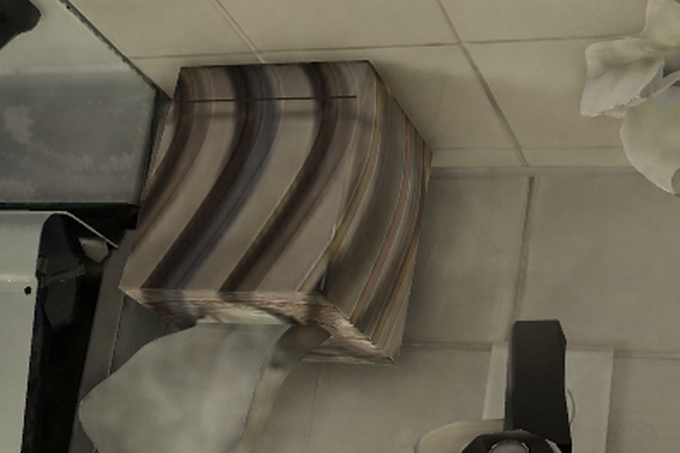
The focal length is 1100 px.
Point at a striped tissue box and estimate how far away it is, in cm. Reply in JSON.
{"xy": [323, 244], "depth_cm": 52.2}
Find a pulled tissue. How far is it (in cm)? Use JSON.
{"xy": [167, 428], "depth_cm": 56.0}
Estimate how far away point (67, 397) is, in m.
0.619
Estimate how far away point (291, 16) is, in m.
0.536
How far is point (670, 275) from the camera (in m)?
0.602
